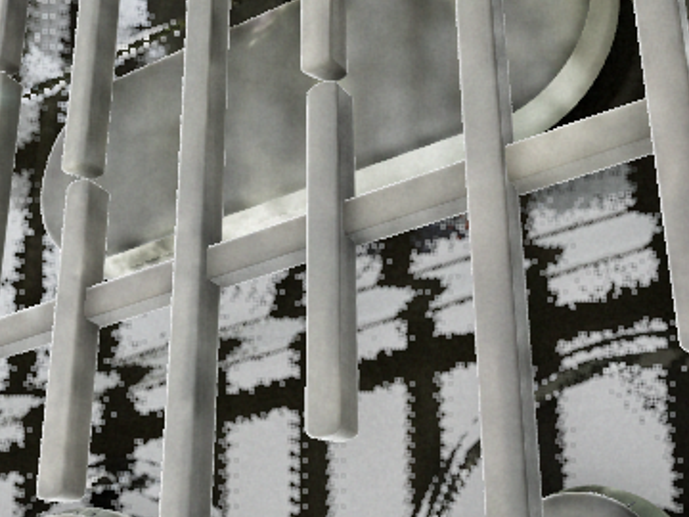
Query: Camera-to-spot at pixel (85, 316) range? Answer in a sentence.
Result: The photo places the spot at pixel (85, 316) at a depth of 38.5 centimeters.
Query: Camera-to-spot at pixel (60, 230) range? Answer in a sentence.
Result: The photo places the spot at pixel (60, 230) at a depth of 46.1 centimeters.
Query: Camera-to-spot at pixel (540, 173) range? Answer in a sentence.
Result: The photo places the spot at pixel (540, 173) at a depth of 29.8 centimeters.
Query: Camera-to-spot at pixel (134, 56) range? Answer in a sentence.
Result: The photo places the spot at pixel (134, 56) at a depth of 50.4 centimeters.
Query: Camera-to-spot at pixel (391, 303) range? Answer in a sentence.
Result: The photo places the spot at pixel (391, 303) at a depth of 38.8 centimeters.
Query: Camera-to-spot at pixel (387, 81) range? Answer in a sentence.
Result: The photo places the spot at pixel (387, 81) at a depth of 38.2 centimeters.
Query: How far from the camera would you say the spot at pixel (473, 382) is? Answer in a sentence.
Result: The camera sees the spot at pixel (473, 382) at a depth of 36.3 centimeters.
